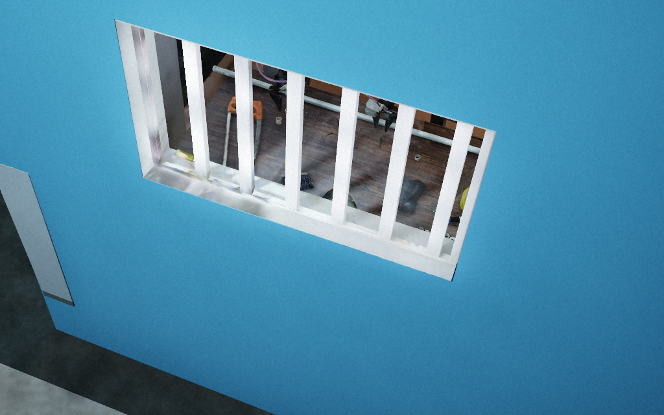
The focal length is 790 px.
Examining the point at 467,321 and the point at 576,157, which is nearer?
the point at 576,157

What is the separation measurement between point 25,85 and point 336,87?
2136 mm

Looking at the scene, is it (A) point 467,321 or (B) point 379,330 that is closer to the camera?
(A) point 467,321

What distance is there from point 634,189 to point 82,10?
1394 mm

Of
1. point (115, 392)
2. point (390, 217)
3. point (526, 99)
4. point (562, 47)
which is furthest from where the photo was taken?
point (115, 392)

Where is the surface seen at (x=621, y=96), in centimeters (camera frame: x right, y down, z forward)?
(58.5, -22.3, 158.8)

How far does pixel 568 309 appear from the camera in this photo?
2108 millimetres

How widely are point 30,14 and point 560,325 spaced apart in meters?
1.646

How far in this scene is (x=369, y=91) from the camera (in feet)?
5.976

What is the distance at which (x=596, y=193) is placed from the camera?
5.873 feet

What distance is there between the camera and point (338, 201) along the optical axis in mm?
2227

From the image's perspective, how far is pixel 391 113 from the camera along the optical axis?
2.715 metres

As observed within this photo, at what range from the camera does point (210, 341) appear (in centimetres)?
298.7

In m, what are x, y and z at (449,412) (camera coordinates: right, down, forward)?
(0.404, 0.709, 2.717)

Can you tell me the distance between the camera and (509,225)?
196.5cm

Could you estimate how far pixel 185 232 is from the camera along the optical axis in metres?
2.520

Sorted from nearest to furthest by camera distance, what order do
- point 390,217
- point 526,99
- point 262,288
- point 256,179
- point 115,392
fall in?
1. point 526,99
2. point 390,217
3. point 256,179
4. point 262,288
5. point 115,392

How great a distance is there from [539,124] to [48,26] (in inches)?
50.36

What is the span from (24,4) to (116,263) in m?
1.072

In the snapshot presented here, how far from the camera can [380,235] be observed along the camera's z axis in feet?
7.420

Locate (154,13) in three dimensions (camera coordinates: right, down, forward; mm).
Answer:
(-427, -466, 1894)

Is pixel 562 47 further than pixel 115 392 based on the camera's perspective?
No

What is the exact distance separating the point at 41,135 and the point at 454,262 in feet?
4.326
